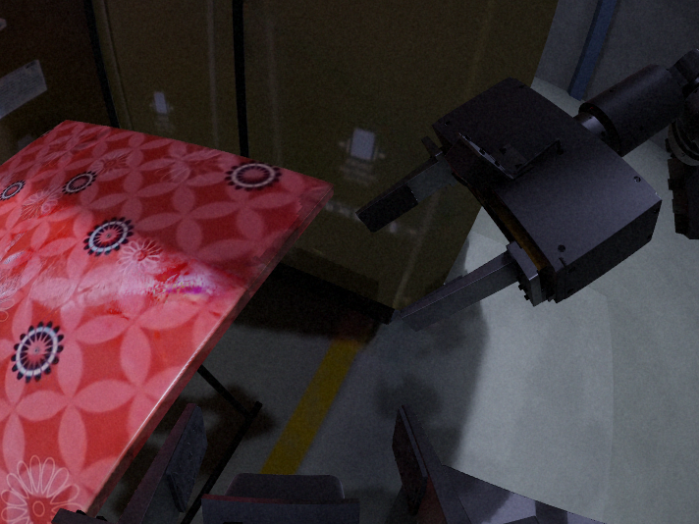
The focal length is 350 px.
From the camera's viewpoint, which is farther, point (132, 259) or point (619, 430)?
point (619, 430)

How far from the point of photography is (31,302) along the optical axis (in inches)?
9.78

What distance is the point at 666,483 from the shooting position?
83.6 cm

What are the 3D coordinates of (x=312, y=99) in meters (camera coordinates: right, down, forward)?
(-0.070, -0.343, 0.690)

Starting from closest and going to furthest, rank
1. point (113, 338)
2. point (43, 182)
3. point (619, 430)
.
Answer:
point (113, 338)
point (43, 182)
point (619, 430)

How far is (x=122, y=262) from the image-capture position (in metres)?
0.30

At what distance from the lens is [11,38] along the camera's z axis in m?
0.46

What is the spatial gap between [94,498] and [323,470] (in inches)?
31.33

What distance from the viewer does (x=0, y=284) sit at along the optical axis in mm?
254

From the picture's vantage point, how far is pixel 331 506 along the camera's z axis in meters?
0.05

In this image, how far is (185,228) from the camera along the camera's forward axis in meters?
0.34

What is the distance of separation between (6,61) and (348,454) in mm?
1411

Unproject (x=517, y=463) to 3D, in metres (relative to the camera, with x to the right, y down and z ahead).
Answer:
(0.550, 0.610, 0.899)

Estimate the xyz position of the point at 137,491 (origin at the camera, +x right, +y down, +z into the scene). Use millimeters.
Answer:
(-68, 74, 82)

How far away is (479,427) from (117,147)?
1.16 meters

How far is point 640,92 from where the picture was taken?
0.558ft

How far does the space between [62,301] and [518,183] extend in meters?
0.39

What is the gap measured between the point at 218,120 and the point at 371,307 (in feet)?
2.44

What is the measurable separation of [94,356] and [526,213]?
1.079 feet

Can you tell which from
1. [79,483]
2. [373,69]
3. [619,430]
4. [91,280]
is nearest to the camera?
[79,483]

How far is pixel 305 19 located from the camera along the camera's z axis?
1.866 ft

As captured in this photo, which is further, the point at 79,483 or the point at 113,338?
the point at 113,338

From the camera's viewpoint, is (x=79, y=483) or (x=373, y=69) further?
(x=373, y=69)
